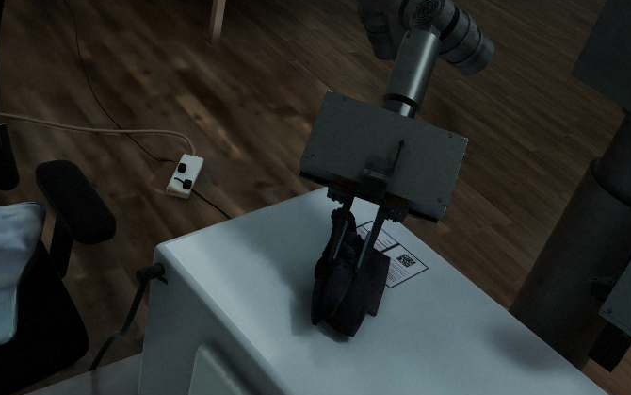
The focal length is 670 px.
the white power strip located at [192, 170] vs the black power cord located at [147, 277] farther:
The white power strip
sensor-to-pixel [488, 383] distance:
62.4 cm
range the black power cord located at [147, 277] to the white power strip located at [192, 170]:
183.5 cm
